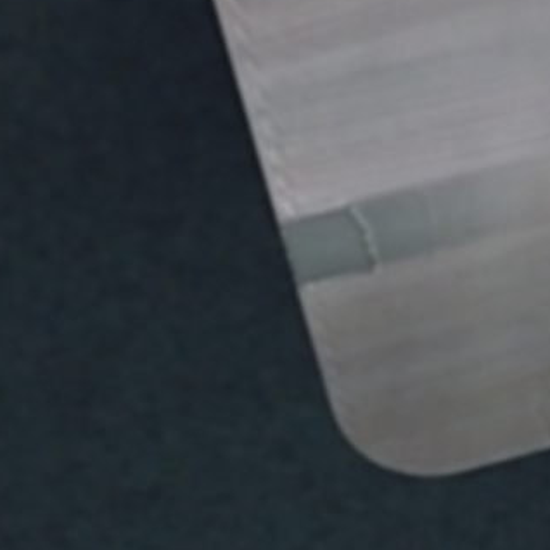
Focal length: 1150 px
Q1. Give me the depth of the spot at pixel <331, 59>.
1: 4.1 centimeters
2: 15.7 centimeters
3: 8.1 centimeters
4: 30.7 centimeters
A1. 4: 30.7 centimeters

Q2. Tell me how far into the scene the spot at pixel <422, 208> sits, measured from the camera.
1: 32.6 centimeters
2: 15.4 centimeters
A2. 1: 32.6 centimeters

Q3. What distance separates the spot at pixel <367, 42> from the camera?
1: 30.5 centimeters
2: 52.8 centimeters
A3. 1: 30.5 centimeters

